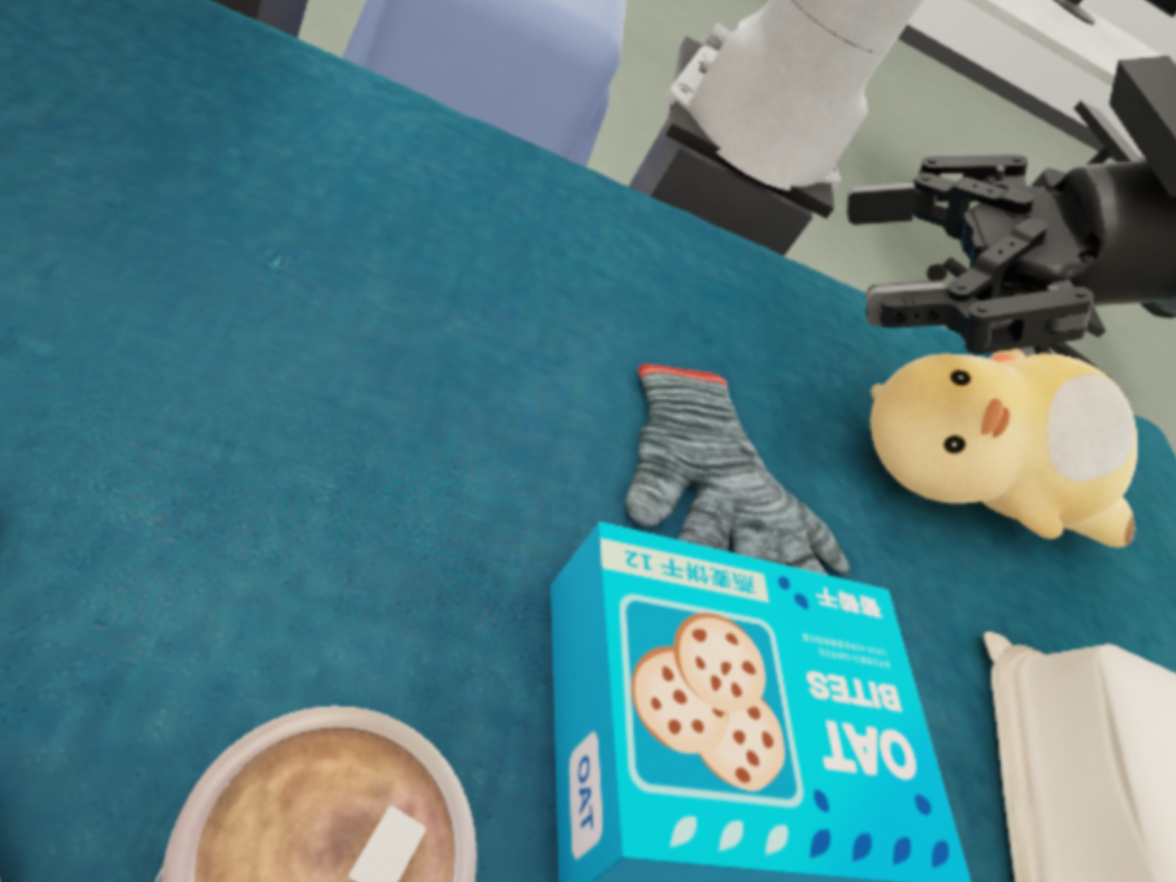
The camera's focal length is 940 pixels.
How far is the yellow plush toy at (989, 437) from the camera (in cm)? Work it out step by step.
Actual size: about 17.8 cm
Opposite edges: (870, 423), (1137, 456)
Size in pixels = sqrt((1137 - 870)^2 + (456 - 423)^2) = 269 px
Depth = focal length * actual size / size in pixels = 940 * 17.8 / 269 = 62.2 cm
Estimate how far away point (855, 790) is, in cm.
38.6
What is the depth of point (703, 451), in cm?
55.0
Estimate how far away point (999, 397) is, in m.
0.59
